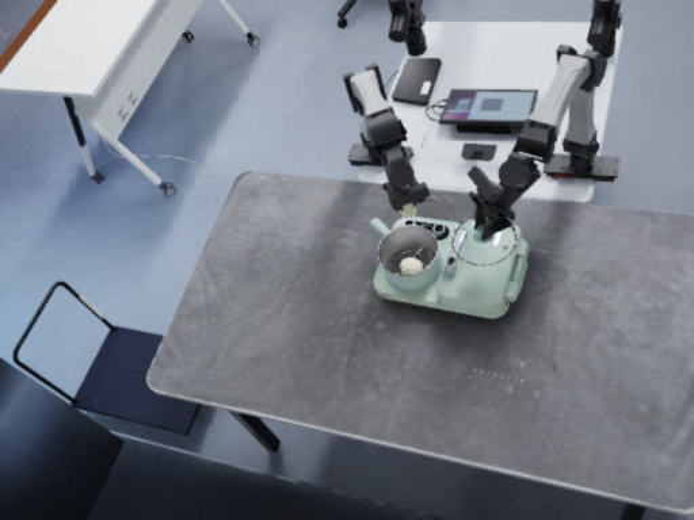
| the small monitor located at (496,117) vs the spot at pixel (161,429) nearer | the small monitor located at (496,117) |
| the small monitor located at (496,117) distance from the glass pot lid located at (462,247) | 0.6 m |
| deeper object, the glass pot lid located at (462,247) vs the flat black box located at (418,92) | the flat black box |
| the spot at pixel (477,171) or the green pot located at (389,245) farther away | the green pot located at (389,245) |
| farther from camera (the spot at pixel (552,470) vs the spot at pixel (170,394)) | the spot at pixel (170,394) |
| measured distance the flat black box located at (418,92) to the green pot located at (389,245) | 0.7 m |
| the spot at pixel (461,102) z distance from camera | 2.1 m |
